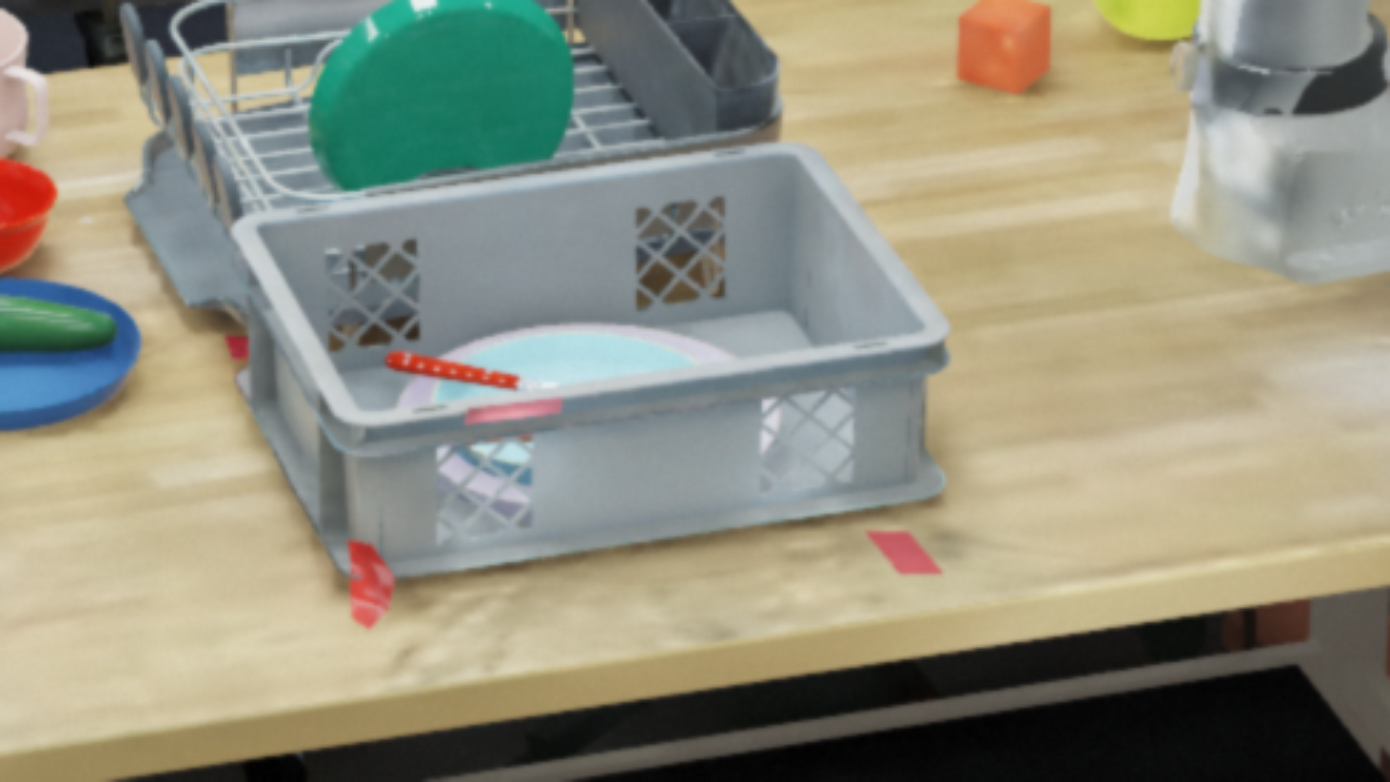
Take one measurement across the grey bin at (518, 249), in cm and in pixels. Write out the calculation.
Actual size ≈ 46.1 cm
Opposite edges: (248, 406), (941, 311)
Apparent size = √((941 - 248)² + (406 - 311)²) = 699 px
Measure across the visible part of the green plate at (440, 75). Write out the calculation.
Actual size ≈ 17.7 cm
Opposite edges: (311, 102), (573, 59)
Apparent size = √((573 - 311)² + (102 - 59)²) = 266 px
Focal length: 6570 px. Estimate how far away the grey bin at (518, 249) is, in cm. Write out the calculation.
Distance = focal length × actual size / apparent size = 6570 × 46.1 / 699 = 433.3 cm
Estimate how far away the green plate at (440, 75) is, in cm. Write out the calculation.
Distance = focal length × actual size / apparent size = 6570 × 17.7 / 266 = 437.2 cm
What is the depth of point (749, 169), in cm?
431.2
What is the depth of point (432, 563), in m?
4.04
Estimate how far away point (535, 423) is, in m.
4.02
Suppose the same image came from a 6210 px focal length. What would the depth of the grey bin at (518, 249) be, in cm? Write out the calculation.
Distance = focal length × actual size / apparent size = 6210 × 46.1 / 699 = 409.6 cm
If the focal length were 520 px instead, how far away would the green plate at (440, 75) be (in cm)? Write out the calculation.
Distance = focal length × actual size / apparent size = 520 × 17.7 / 266 = 34.6 cm
